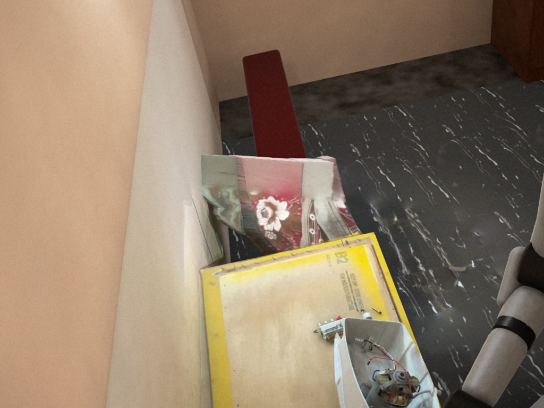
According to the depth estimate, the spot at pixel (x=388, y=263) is 2.20 meters from the camera.
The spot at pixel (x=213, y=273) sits 1.61 meters from the camera.
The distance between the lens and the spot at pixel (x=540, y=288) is 0.98 meters.
